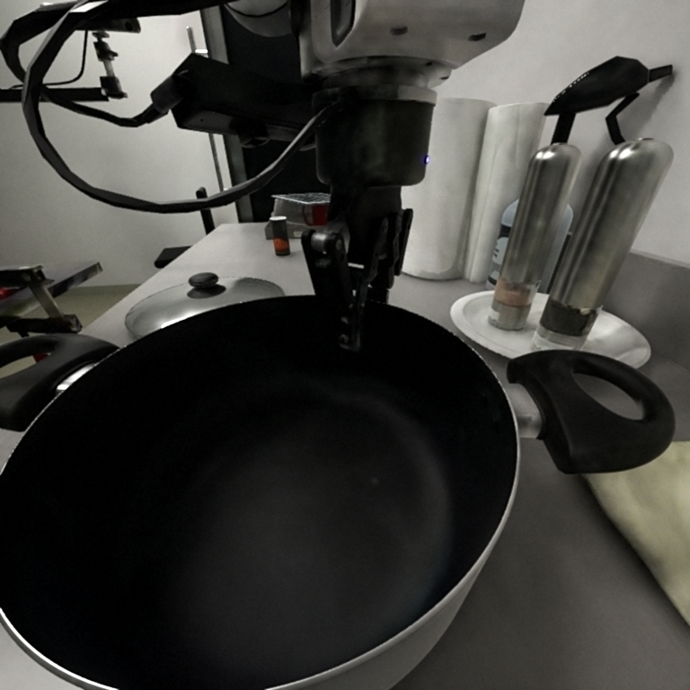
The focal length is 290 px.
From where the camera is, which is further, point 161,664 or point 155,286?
point 155,286

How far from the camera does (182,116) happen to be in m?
0.17

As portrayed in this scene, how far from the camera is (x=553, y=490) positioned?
0.22m

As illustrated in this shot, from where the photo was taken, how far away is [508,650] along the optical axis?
0.486 ft

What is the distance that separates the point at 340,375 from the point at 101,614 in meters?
0.22

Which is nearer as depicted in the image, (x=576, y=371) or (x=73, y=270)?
(x=576, y=371)

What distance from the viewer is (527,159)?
0.47 metres

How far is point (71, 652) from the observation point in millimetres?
98

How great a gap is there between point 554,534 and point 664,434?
0.366 feet

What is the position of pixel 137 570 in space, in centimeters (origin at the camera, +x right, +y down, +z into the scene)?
(-12.3, 13.3, 17.4)

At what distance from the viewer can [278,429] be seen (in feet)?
0.89

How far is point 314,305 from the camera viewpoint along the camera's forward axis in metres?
0.28

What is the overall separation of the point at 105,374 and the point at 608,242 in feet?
1.40

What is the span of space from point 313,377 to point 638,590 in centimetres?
26.9

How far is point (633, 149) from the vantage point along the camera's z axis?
246mm

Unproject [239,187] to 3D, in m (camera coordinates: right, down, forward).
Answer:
(-0.043, -0.065, 0.121)

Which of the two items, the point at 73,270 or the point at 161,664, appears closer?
the point at 161,664
